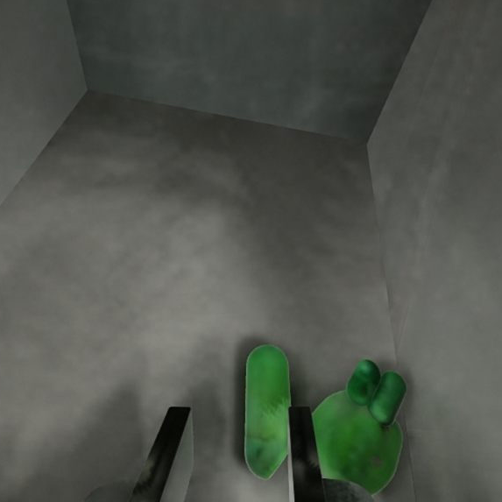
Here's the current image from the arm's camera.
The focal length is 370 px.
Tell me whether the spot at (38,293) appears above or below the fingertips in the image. The spot at (38,293) appears above the fingertips in the image.
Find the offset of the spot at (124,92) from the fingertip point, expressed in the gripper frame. 10.9 cm to the left, 15.0 cm up and 20.7 cm forward to reach the spot at (124,92).
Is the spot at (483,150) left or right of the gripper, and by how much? I'd say 10.1 cm to the right.
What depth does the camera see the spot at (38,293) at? I'd estimate 19.2 cm.
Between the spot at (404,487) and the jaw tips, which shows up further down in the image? In the image, the spot at (404,487) appears further down.
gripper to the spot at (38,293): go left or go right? Left, no doubt.
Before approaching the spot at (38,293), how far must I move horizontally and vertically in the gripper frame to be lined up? The sideways and vertical offset from the gripper's axis to the spot at (38,293) is 11.0 cm to the left and 2.2 cm up.
